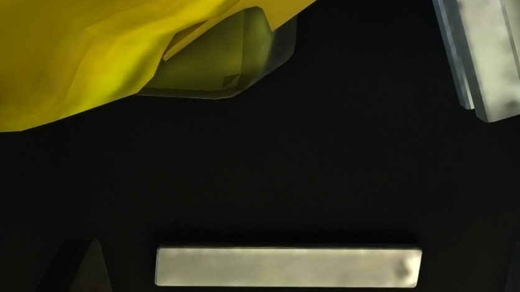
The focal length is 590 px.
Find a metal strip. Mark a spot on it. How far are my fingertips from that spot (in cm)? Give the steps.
Where the fingertips would meet: pixel (308, 233), depth ≈ 12.8 cm
Metal strip: pixel (259, 263), depth ≈ 12.9 cm
Ahead = object depth - fingertip depth = 12.9 - 12.8 = 0.1 cm
Right of the fingertips ≈ -1.1 cm
Down from the fingertips ≈ 0.7 cm
Total distance = sqrt(ahead^2 + right^2 + down^2) = sqrt(0.1^2 + (-1.1)^2 + 0.7^2) = 1.3 cm
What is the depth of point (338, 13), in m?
0.125
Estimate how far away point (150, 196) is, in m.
0.131
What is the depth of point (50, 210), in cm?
13.1
